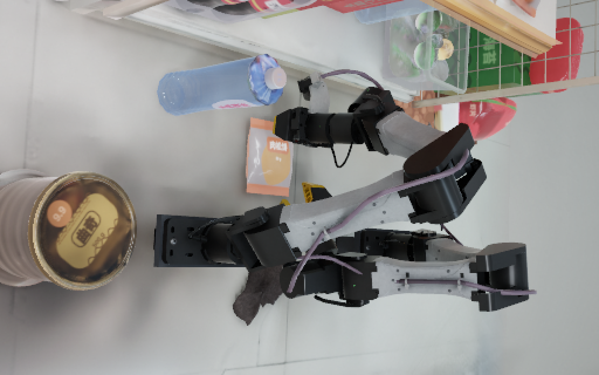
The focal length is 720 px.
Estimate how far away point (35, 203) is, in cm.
90.9
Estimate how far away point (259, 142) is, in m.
1.390
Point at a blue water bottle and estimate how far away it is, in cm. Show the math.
Location: (184, 100)
Edges: (215, 64), (224, 108)
Size in the image = sqrt((224 - 215)**2 + (108 - 64)**2) = 45 px
True size ~ 7.2 cm
Depth = focal length * true size / size in the image = 720 * 7.2 / 45 = 115.2 cm
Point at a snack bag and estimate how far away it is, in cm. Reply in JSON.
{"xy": [261, 176], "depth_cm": 139.5}
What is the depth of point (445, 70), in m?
1.552
